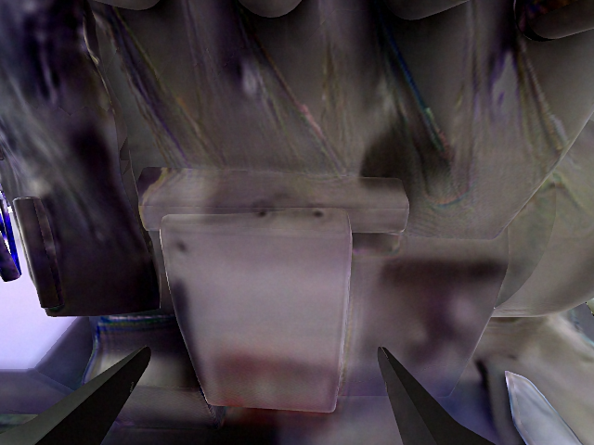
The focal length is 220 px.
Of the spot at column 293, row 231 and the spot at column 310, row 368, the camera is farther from the spot at column 310, row 368.
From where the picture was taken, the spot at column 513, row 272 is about 0.10 m away.
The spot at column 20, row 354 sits 0.09 m from the camera.
